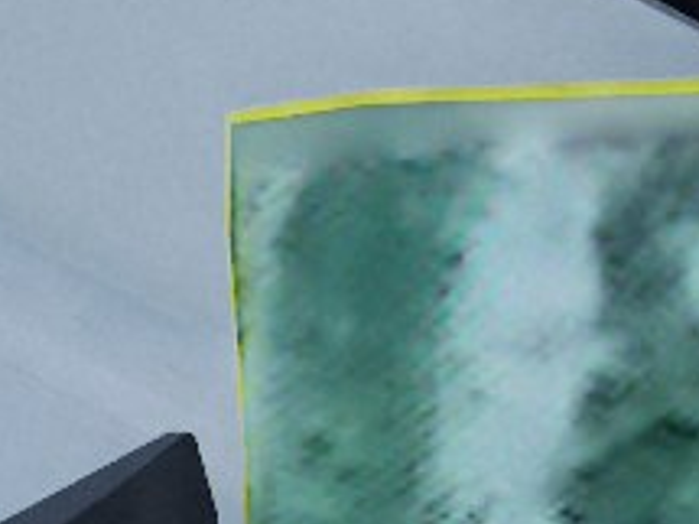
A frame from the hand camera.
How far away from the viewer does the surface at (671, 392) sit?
approx. 107 mm
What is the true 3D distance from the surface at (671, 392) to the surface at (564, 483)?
approx. 15 mm
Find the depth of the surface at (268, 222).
approx. 113 mm
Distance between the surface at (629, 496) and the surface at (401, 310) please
approx. 31 mm
